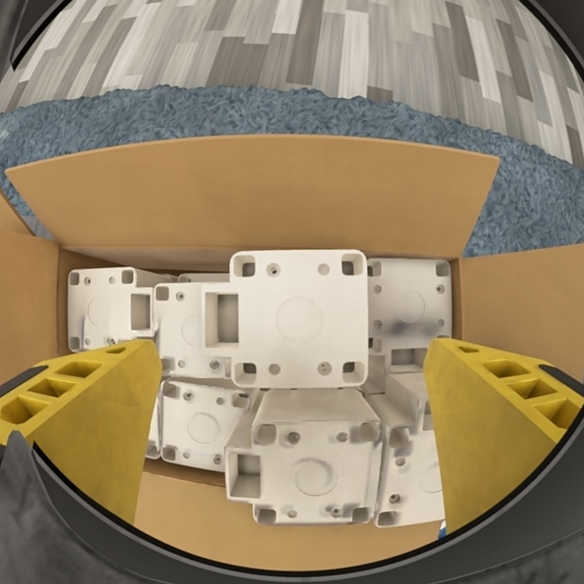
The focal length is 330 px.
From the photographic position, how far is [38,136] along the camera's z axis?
58.6 centimetres

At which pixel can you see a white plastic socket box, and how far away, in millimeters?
[281, 337], 141 millimeters

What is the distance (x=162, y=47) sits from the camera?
1.995 ft

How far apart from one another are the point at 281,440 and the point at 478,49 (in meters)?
0.984

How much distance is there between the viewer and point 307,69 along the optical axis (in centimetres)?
59.7

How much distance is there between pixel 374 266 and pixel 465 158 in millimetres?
103

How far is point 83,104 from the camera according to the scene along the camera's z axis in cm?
58.6

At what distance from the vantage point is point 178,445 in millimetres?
196

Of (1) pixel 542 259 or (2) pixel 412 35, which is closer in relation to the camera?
(1) pixel 542 259

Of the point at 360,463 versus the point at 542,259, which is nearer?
the point at 360,463

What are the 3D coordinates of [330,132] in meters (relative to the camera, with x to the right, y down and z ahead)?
(0.077, -0.303, 0.571)

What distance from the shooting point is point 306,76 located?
59.6 cm

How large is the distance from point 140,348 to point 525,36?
4.026 ft

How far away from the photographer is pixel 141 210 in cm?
16.6

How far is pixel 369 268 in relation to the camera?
0.735 feet

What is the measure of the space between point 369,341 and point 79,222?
210 mm

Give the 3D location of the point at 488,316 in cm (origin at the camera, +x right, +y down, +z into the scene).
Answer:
(12.2, 1.5, 17.7)

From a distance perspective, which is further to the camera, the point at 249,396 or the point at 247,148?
the point at 249,396
